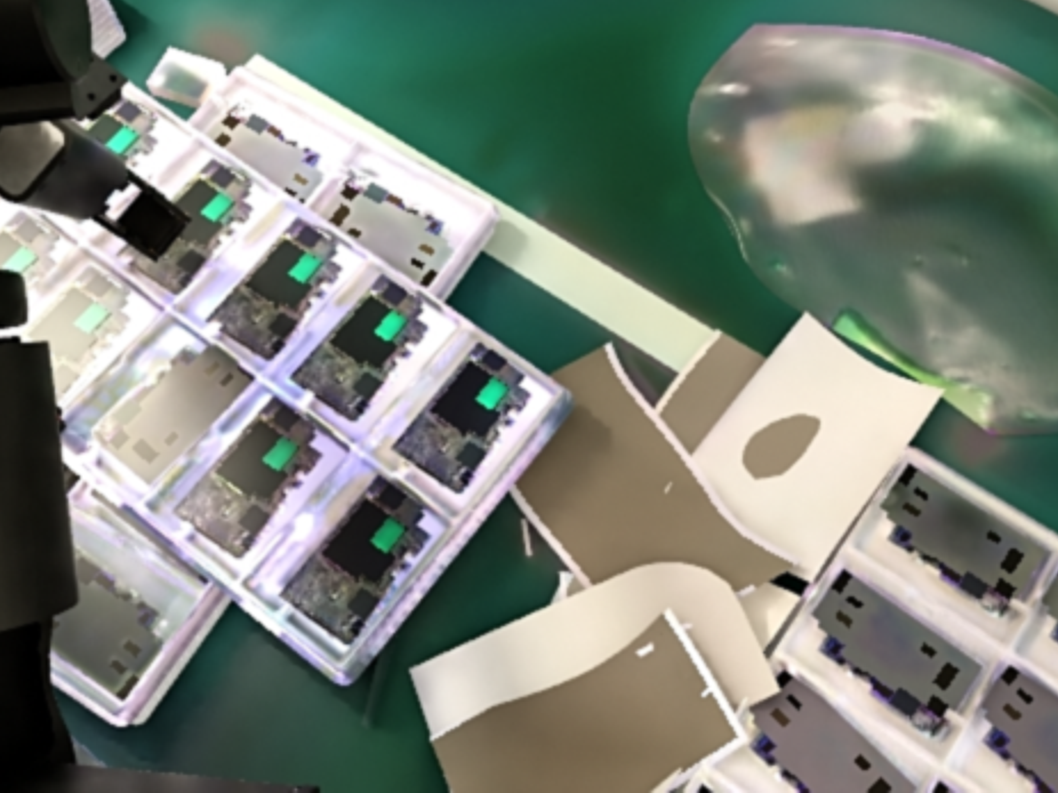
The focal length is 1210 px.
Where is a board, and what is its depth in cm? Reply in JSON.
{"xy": [147, 437], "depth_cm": 74.6}
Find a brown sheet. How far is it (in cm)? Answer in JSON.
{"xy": [702, 391], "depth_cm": 80.7}
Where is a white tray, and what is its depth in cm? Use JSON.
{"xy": [462, 218], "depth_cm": 83.7}
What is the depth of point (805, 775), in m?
0.682
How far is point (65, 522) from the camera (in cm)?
42.4
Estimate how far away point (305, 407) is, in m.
0.755
